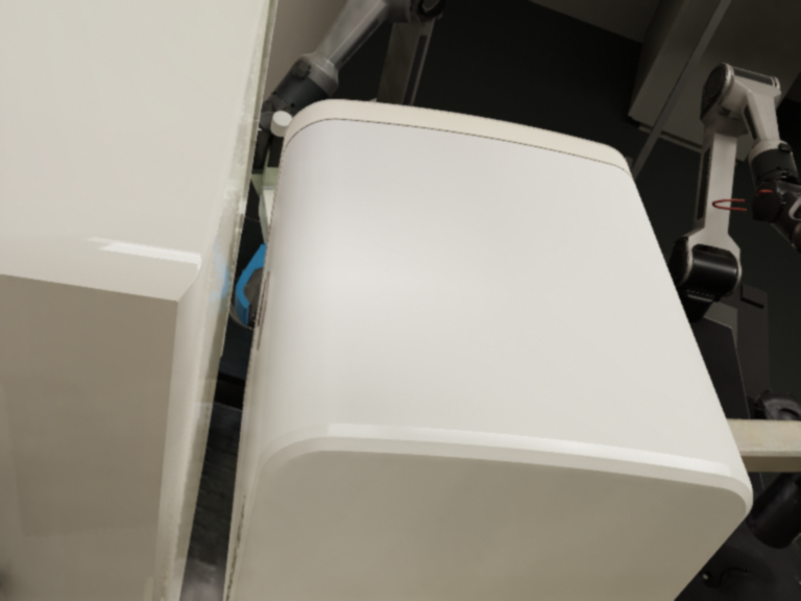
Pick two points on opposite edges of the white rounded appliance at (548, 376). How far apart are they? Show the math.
True span ~ 25.8 cm
Endpoints: (251, 346), (716, 393)
Span in pixels = sqrt((716 - 251)**2 + (393 - 346)**2) = 467 px
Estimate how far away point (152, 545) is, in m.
0.436
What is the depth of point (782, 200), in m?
1.158
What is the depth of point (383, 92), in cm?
123.4
